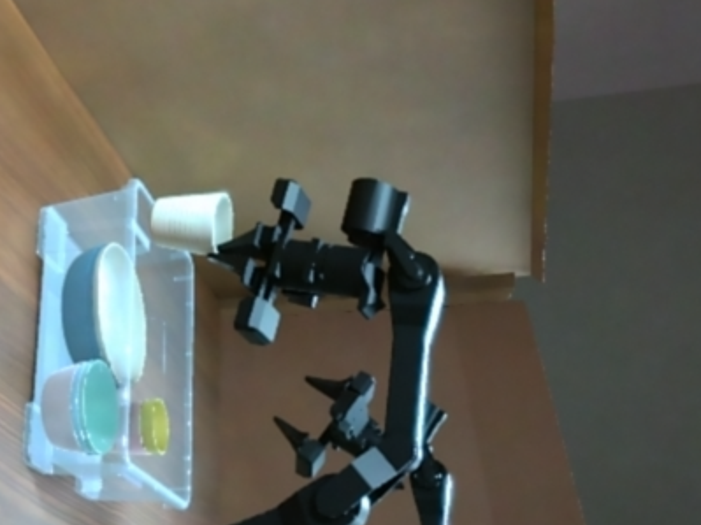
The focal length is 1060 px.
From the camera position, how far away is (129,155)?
5.671 feet

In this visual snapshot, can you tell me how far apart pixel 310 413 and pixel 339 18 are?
100.1 centimetres

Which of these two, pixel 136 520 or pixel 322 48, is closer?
pixel 322 48

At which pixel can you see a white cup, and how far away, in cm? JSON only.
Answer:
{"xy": [195, 215], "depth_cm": 121.7}

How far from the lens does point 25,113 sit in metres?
1.372

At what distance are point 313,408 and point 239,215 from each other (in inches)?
19.27

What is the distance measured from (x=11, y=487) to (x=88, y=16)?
0.625 metres

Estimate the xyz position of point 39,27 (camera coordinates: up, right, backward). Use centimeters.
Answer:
(31.7, -41.9, -142.1)

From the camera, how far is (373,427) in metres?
1.600

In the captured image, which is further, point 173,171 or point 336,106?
point 173,171

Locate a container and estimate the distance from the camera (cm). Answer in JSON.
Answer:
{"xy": [99, 362], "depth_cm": 127.7}

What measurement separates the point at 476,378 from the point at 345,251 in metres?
1.087

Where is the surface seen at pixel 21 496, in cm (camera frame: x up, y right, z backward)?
(-27.9, -39.2, -123.3)

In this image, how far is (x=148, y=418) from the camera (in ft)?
4.620

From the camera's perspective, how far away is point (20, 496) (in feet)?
4.028

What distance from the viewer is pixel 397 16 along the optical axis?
4.749ft

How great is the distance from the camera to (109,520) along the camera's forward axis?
59.60 inches

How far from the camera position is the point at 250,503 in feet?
7.048

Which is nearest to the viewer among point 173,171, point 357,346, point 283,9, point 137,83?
point 283,9
